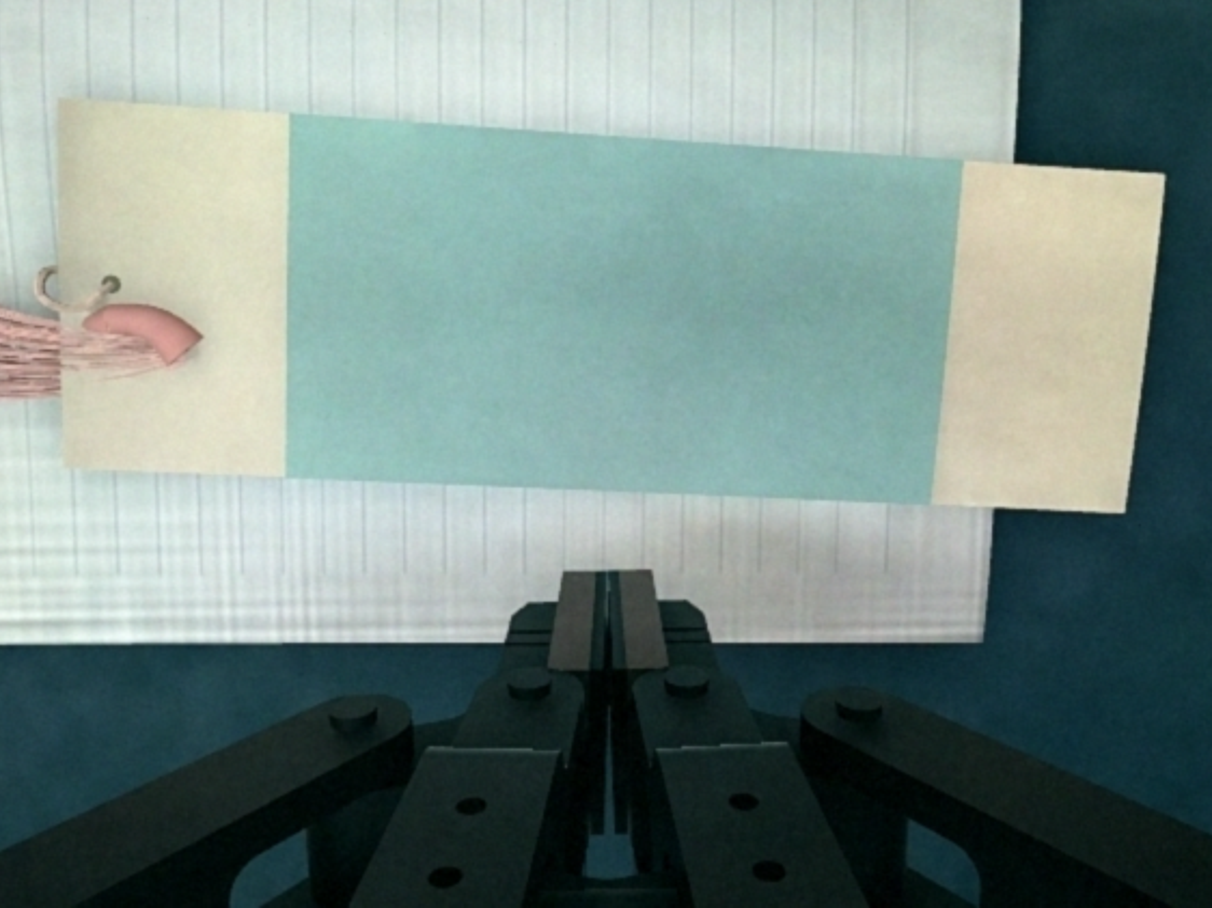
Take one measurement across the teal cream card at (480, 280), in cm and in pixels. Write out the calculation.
Actual span ≈ 6.9 cm
Edge pixels: (467, 485), (491, 127)
Span in the image = sqrt((491 - 467)^2 + (485 - 127)^2) = 359 px
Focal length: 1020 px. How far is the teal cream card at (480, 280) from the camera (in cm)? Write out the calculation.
Depth = focal length * actual span / span in the image = 1020 * 6.9 / 359 = 19.6 cm
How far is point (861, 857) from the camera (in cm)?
10.6
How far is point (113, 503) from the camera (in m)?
0.201
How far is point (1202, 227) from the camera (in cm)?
21.4
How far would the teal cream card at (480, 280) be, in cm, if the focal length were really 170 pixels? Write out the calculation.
Depth = focal length * actual span / span in the image = 170 * 6.9 / 359 = 3.3 cm
